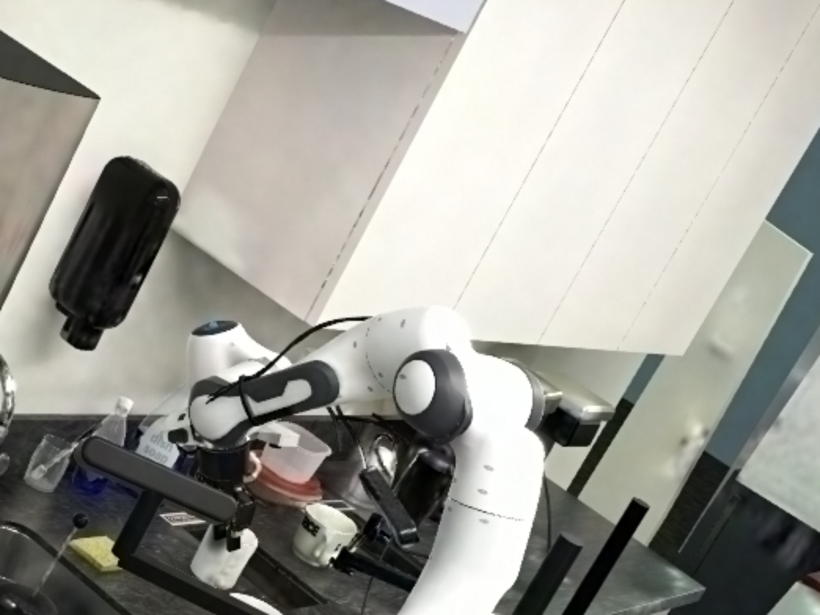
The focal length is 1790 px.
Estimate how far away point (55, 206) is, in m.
2.618
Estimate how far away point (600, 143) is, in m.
3.140
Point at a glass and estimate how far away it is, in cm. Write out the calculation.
Location: (47, 472)
Edge pixels: (36, 488), (61, 438)
Size in pixels = √((61 − 36)² + (488 − 438)²) = 56 px
Real size ≈ 9.2 cm
Distance = focal length × real size / size in pixels = 1790 × 9.2 / 56 = 294.1 cm
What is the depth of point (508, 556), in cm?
218.7
